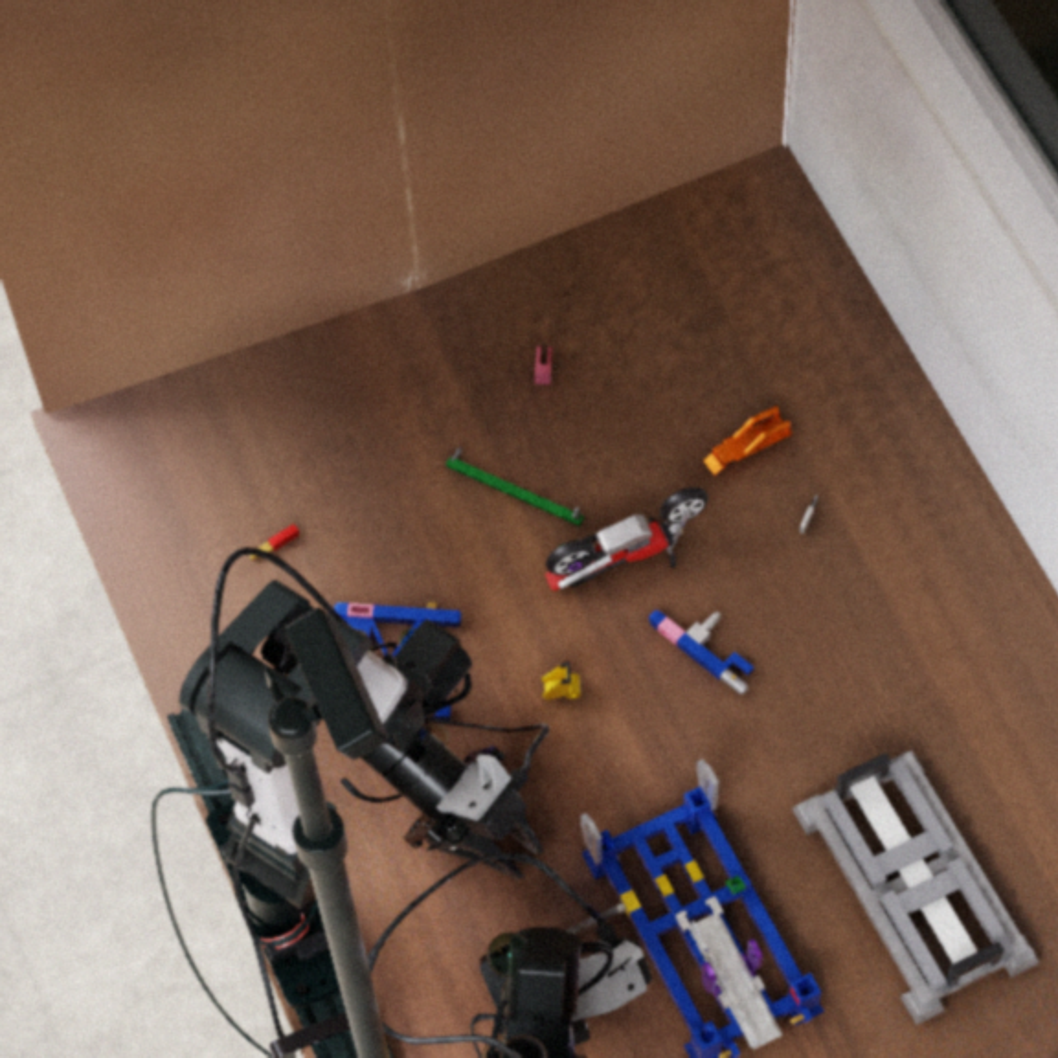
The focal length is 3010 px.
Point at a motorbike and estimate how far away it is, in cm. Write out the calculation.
Location: (689, 504)
Edges: (551, 586), (685, 525)
Size in pixels = √((685 - 551)² + (586 - 525)²) = 147 px
True size ≈ 13.8 cm
Distance from the camera = focal length · true size / size in pixels = 3010 · 13.8 / 147 = 282.6 cm
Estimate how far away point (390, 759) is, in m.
2.61
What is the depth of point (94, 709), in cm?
355.9
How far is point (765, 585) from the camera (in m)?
2.83
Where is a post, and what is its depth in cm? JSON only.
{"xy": [697, 651], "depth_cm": 278.2}
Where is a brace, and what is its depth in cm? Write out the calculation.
Location: (454, 465)
Edges: (451, 455), (582, 523)
Size in pixels = √((582 - 451)² + (523 - 455)²) = 148 px
True size ≈ 14.4 cm
Distance from the camera = focal length · true size / size in pixels = 3010 · 14.4 / 148 = 292.9 cm
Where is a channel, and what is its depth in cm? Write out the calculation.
Location: (746, 994)
Edges: (703, 920), (767, 1042)
Size in pixels = √((767 - 703)² + (1042 - 920)²) = 138 px
True size ≈ 12.3 cm
Distance from the camera = focal length · true size / size in pixels = 3010 · 12.3 / 138 = 268.3 cm
